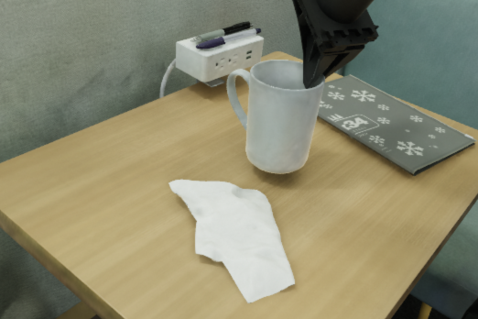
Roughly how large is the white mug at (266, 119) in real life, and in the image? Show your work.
Physical size: about 13.8 cm
Edges: (256, 166), (280, 59)
Size in pixels = sqrt((280 - 256)^2 + (166 - 59)^2) = 110 px
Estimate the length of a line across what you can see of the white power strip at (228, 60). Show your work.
Physical size: about 15.0 cm
Edges: (175, 63), (260, 59)
Size in pixels = sqrt((260 - 175)^2 + (63 - 59)^2) = 85 px
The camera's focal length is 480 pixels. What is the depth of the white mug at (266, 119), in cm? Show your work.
Distance from the camera = focal length * physical size / size in pixels = 480 * 13.8 / 110 = 60.2 cm
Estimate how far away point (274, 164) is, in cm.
60.5
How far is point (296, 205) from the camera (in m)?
0.603
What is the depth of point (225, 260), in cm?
50.4
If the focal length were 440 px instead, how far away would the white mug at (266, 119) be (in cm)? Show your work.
Distance from the camera = focal length * physical size / size in pixels = 440 * 13.8 / 110 = 55.2 cm
